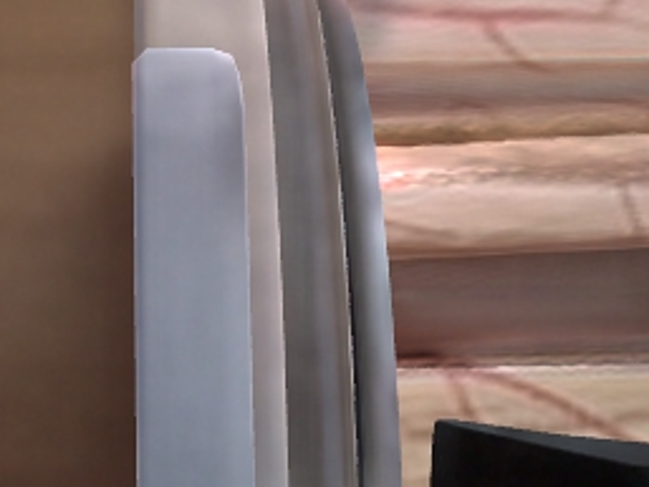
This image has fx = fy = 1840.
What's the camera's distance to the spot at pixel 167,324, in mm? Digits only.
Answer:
231
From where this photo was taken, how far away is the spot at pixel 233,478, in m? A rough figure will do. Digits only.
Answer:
0.23
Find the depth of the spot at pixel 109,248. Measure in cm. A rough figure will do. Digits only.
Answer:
27
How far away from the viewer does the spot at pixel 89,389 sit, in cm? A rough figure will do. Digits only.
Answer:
26
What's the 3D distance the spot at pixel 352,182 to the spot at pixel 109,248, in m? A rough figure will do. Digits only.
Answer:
0.05
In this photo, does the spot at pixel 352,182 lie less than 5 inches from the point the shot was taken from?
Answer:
no
